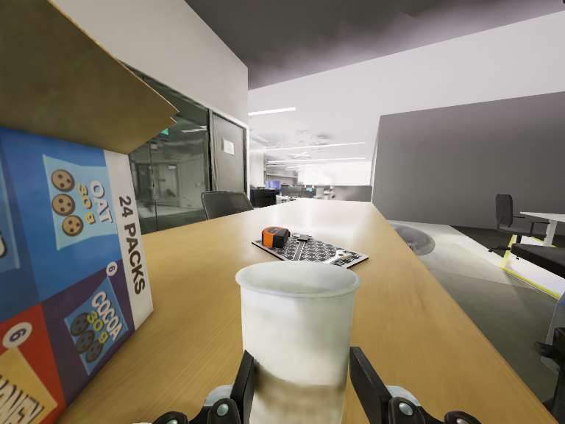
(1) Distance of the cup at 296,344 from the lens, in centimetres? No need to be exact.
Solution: 10 centimetres
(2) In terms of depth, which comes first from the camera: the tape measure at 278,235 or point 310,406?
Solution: point 310,406
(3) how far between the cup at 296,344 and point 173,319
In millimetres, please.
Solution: 244 millimetres
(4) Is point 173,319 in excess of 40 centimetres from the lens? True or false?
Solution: false
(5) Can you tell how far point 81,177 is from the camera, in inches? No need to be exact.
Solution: 7 inches
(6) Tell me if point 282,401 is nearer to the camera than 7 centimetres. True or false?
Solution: false
